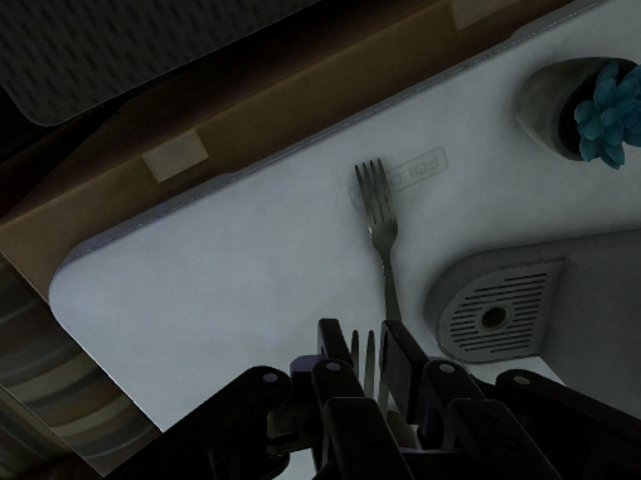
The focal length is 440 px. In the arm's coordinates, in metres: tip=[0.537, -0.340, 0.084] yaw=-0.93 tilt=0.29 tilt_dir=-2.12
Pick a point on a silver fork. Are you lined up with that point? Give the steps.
Silver fork: at (383, 234)
Going straight down, the gripper lands at: (292, 182)
Gap right in the picture ≈ 0.069 m
Gap up in the picture ≈ -0.036 m
Picture right, in the arm's axes = (cos(yaw), sin(yaw)) = (cos(-0.93), sin(-0.93)) = (0.598, -0.802)
Picture up, in the arm's axes = (-sin(yaw), cos(yaw)) = (0.802, 0.598)
Move = gap right * picture right + gap up * picture up = 0.069 * (0.598, -0.802) + (-0.036) * (0.802, 0.598) = (0.012, -0.077) m
Target = tip + move = (0.537, -0.340) + (0.012, -0.077) = (0.549, -0.417) m
Distance to move = sqrt(0.012^2 + (-0.077)^2) = 0.078 m
Lined up (within 0.02 m)? 0.078 >= 0.02, so no
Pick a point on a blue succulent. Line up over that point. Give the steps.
Blue succulent: at (606, 112)
Going straight down, the gripper lands at: (292, 182)
Gap right in the picture ≈ 0.164 m
Gap up in the picture ≈ 0.064 m
Picture right, in the arm's axes = (cos(yaw), sin(yaw)) = (cos(-0.93), sin(-0.93)) = (0.598, -0.802)
Picture up, in the arm's axes = (-sin(yaw), cos(yaw)) = (0.802, 0.598)
Move = gap right * picture right + gap up * picture up = 0.164 * (0.598, -0.802) + 0.064 * (0.802, 0.598) = (0.149, -0.093) m
Target = tip + move = (0.537, -0.340) + (0.149, -0.093) = (0.686, -0.433) m
Distance to move = sqrt(0.149^2 + (-0.093)^2) = 0.176 m
Already lined up (within 0.02 m)? 0.176 >= 0.02, so no
